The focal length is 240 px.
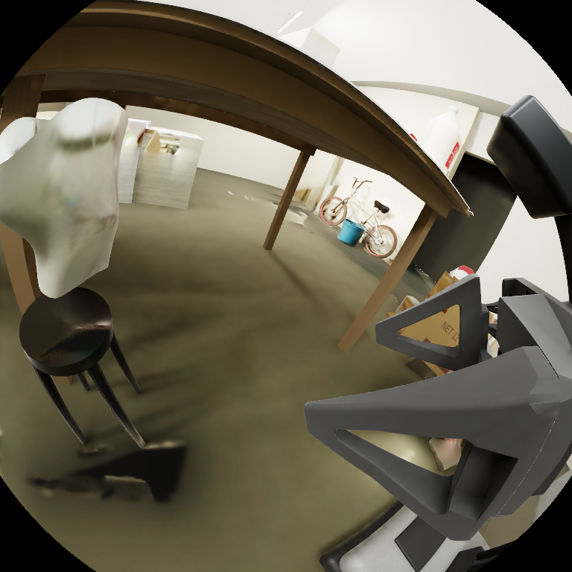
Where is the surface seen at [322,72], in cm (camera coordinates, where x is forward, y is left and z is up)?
(25.2, -5.5, 32.2)

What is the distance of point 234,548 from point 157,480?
27.5cm

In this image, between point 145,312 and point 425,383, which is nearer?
point 425,383

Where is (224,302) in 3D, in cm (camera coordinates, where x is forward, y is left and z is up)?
(115.2, 30.7, -8.0)

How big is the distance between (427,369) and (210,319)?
1.373 m

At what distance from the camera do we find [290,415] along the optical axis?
2.494 feet

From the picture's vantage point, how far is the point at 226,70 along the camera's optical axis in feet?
0.789

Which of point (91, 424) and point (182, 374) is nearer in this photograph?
point (91, 424)

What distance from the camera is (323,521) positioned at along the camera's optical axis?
44.7 centimetres

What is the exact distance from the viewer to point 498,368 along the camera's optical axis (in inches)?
1.39

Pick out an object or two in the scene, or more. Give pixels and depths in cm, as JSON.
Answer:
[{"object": "stool", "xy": [73, 334], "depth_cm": 23.8}]

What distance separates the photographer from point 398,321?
0.467 feet

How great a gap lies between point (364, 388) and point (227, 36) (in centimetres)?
123.4

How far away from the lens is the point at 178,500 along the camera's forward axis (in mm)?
387

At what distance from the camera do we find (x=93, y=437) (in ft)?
1.339

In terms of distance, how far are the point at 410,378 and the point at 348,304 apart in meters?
0.679

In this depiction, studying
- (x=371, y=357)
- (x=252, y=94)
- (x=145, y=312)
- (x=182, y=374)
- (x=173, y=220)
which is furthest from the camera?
(x=173, y=220)

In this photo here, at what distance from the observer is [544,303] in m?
0.049
